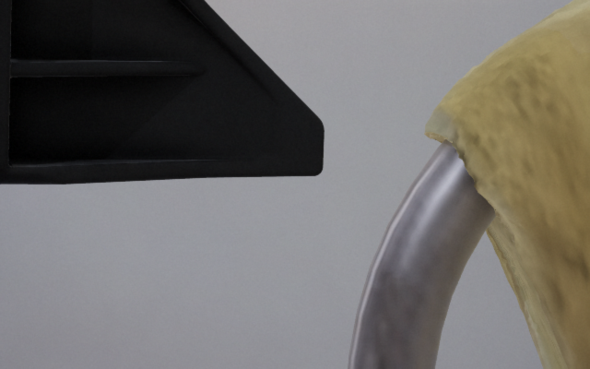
Looking through the camera, the spot at pixel 131,153 is about 465 mm away.
The 3D distance between the spot at pixel 131,153 and the spot at pixel 445,209 comes to 102 mm.
The spot at pixel 469,202 and the spot at pixel 557,281 are 31 mm apart.
